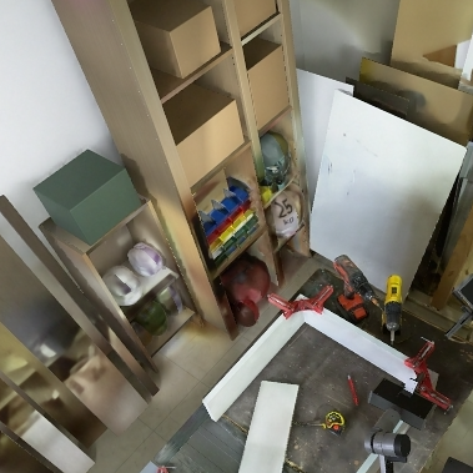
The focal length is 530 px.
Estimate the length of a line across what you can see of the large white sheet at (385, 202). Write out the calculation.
Real span ~ 65.8 cm
Edges: (319, 174), (436, 224)
Apparent span = sqrt((436 - 319)**2 + (224 - 174)**2) = 127 px
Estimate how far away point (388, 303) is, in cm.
158.5
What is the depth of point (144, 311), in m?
2.587
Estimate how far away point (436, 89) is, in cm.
230.4
